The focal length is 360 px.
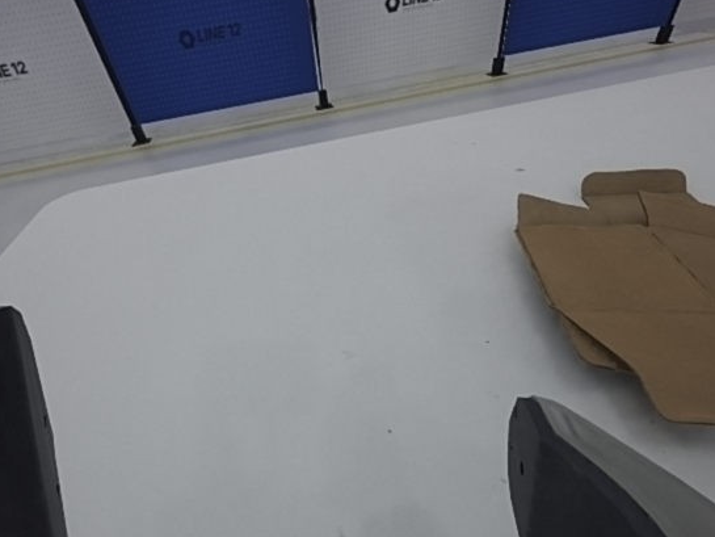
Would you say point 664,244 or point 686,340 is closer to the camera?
point 686,340

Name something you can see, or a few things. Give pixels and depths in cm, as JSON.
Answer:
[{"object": "brown cardboard carton", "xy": [656, 285], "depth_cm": 21.2}]

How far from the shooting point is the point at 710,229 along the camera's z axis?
0.865ft

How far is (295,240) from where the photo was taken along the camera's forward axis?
0.308m

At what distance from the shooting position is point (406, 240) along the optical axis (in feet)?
0.977

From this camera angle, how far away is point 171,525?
14.7cm

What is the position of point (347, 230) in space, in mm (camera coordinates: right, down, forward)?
(-11, -34, 316)

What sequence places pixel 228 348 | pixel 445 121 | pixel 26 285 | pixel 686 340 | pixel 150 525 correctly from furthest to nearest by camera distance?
pixel 445 121, pixel 26 285, pixel 228 348, pixel 686 340, pixel 150 525

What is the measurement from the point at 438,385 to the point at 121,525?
16.0 cm

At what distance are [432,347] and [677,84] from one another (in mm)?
592

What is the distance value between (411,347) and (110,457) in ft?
0.552

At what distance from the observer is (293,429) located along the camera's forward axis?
0.586 feet

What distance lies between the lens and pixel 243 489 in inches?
6.23

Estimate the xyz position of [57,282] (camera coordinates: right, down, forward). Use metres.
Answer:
(-0.257, 0.012, 0.283)

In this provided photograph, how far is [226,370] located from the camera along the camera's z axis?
0.207 meters

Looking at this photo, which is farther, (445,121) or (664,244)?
(445,121)

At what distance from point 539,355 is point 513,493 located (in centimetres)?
15.8

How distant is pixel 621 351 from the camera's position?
0.179 m
